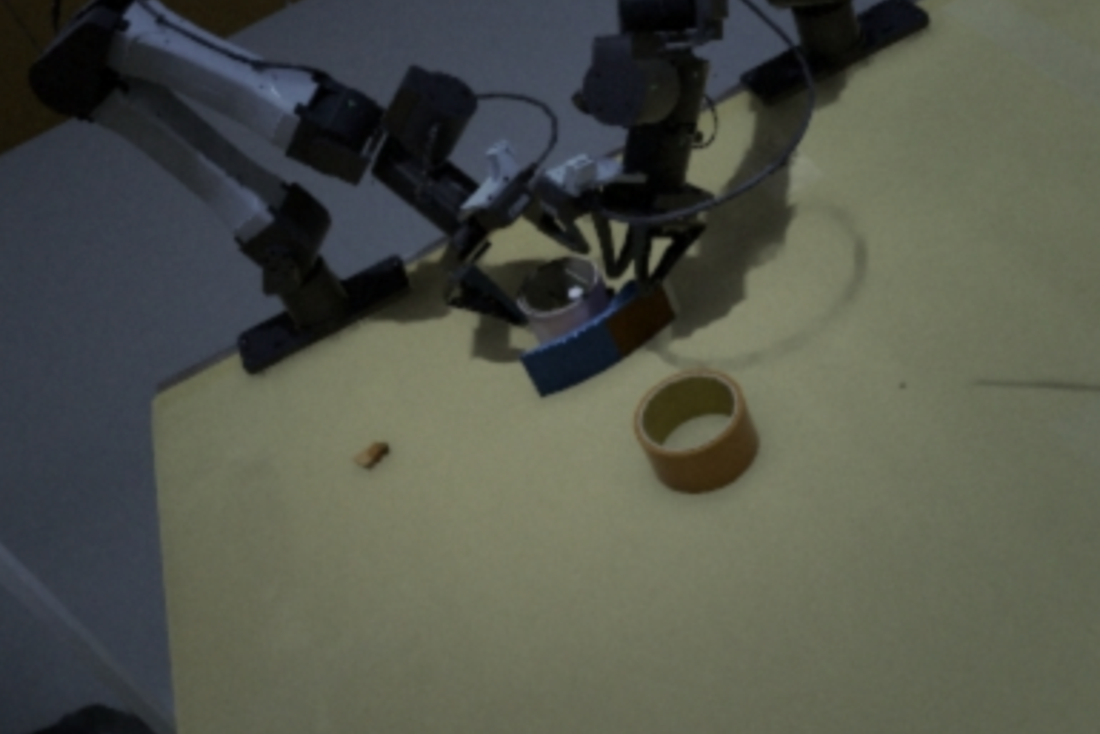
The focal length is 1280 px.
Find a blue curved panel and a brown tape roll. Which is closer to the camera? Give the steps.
Blue curved panel: at (575, 358), depth ≈ 114.7 cm
Brown tape roll: at (710, 475), depth ≈ 100.2 cm
Depths: 100.2 < 114.7
Closer: brown tape roll
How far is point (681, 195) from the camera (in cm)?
106.9
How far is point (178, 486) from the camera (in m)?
1.28
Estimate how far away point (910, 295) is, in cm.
108.8
